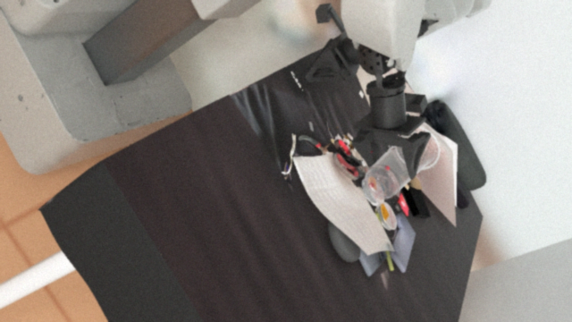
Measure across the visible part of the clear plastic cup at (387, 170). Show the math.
Physical size ≈ 6.1 cm
Opposite edges: (377, 161), (403, 186)
Apparent size = √((403 − 377)² + (186 − 161)²) = 36 px
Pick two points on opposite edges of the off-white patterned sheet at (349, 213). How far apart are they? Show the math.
Physical size ≈ 21.7 cm
Opposite edges: (306, 156), (378, 251)
Apparent size = √((378 − 306)² + (251 − 156)²) = 119 px
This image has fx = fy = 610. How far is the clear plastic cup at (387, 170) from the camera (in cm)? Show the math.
Depth = focal length × physical size / apparent size = 610 × 6.1 / 36 = 103.4 cm
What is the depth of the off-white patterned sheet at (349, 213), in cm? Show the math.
Depth = focal length × physical size / apparent size = 610 × 21.7 / 119 = 111.2 cm
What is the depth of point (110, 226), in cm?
74.5
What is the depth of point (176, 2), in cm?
136.3
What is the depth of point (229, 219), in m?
0.860
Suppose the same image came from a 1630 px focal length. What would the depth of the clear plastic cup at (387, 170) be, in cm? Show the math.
Depth = focal length × physical size / apparent size = 1630 × 6.1 / 36 = 276.2 cm
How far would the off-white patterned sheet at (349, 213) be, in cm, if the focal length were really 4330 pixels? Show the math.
Depth = focal length × physical size / apparent size = 4330 × 21.7 / 119 = 789.6 cm
